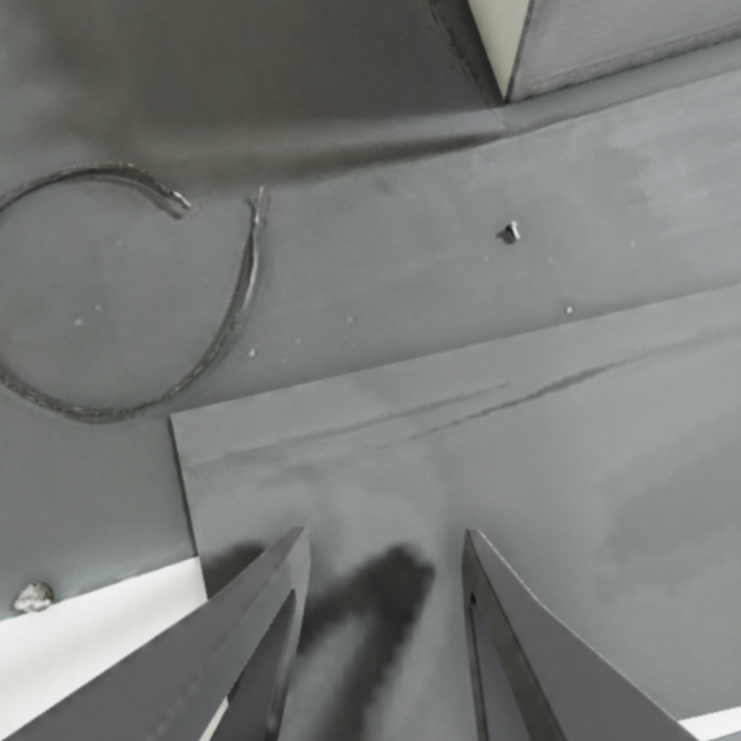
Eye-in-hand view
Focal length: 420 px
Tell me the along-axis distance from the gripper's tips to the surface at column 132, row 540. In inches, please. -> 0.4 in.
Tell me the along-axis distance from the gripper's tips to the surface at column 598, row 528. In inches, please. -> 0.5 in.
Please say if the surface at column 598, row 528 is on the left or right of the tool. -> Right.
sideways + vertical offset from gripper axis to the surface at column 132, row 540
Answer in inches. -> Left: 3.0 in and down: 0.4 in.
